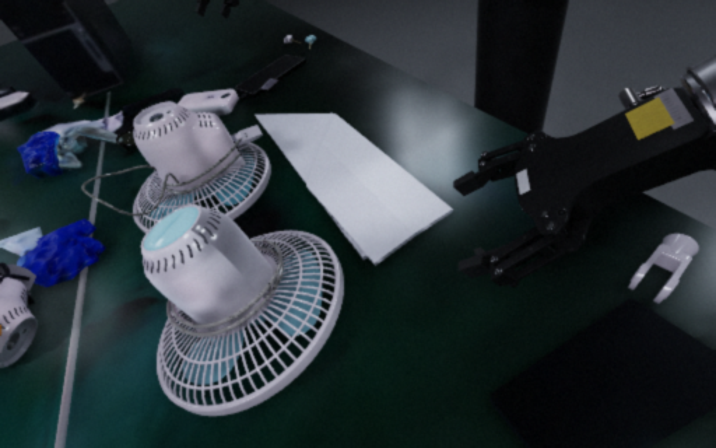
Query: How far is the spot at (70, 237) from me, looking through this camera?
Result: roughly 55.5 cm
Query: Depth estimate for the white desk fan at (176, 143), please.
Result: roughly 45.7 cm
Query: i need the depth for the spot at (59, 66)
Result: roughly 91.7 cm
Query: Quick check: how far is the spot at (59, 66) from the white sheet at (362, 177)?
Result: roughly 94.6 cm
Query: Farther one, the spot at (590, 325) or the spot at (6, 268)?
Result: the spot at (6, 268)
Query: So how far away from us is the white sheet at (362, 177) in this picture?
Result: roughly 50.2 cm
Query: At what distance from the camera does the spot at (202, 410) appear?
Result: roughly 30.5 cm
